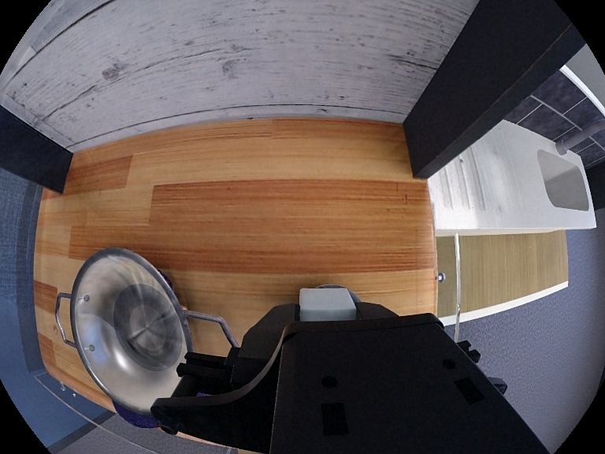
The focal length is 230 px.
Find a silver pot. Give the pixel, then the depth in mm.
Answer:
(121, 336), 113 mm

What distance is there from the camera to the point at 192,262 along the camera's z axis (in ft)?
0.453

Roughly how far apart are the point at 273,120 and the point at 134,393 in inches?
8.23

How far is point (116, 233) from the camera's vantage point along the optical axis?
0.140 metres

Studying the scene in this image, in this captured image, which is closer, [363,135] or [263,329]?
[263,329]

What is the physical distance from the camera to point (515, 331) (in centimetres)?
67.7

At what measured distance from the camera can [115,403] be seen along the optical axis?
0.346 ft

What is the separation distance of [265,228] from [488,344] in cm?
108.2

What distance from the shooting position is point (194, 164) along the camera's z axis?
150mm

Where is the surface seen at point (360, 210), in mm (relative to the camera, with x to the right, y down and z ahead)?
(37, -10, 145)

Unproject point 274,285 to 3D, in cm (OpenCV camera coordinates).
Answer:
(-1.7, 3.5, 13.6)

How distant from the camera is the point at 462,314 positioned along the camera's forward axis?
243mm

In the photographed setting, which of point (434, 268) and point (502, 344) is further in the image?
point (502, 344)

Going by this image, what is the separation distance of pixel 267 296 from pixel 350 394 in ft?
0.394

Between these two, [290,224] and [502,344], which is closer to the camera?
[290,224]

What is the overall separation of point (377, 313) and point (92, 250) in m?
0.211

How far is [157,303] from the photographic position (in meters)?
0.120

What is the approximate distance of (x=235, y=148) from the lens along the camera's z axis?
0.499 feet
